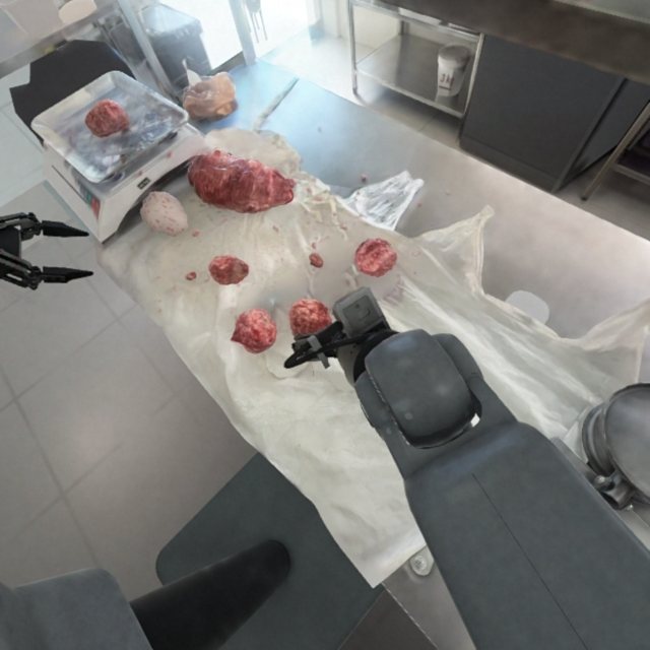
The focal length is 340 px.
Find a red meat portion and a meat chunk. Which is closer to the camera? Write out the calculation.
Red meat portion: pixel (255, 325), depth: about 58.1 cm
Meat chunk: pixel (220, 270), depth: about 66.3 cm
Comparison: 58.1 < 66.3
Closer: red meat portion
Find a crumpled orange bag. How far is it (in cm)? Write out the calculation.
Location: (202, 98)
Edge pixels: (184, 93), (235, 98)
Span in pixels = sqrt((235 - 184)^2 + (98 - 93)^2) = 51 px
Actual span: about 13.8 cm
Depth = focal length * actual span / span in pixels = 340 * 13.8 / 51 = 92.0 cm
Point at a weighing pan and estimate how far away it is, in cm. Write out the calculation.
Location: (142, 114)
Edge pixels: (62, 156), (153, 91)
Span in pixels = sqrt((153 - 62)^2 + (156 - 91)^2) = 112 px
Actual span: about 25.3 cm
Depth = focal length * actual span / span in pixels = 340 * 25.3 / 112 = 76.8 cm
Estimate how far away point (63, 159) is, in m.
0.794
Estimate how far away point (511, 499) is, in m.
0.184
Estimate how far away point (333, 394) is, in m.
0.557
